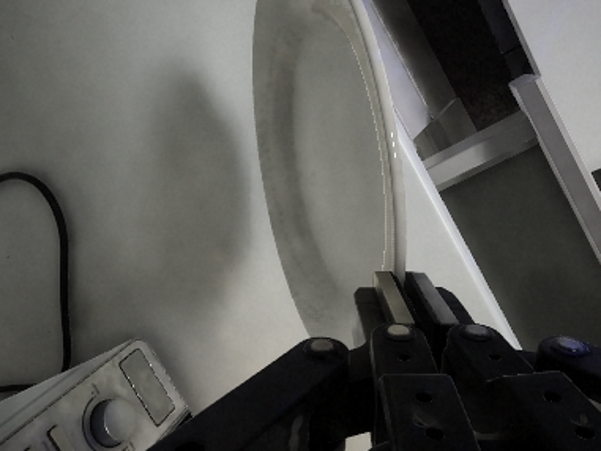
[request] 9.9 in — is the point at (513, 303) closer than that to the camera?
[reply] No.
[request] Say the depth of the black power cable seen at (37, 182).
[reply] About 43.0 cm.
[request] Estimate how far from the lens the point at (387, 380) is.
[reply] About 9.0 cm.
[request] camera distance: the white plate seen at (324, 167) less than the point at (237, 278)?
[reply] Yes.
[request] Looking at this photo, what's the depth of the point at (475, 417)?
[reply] About 10.2 cm.
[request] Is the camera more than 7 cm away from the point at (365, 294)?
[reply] Yes.
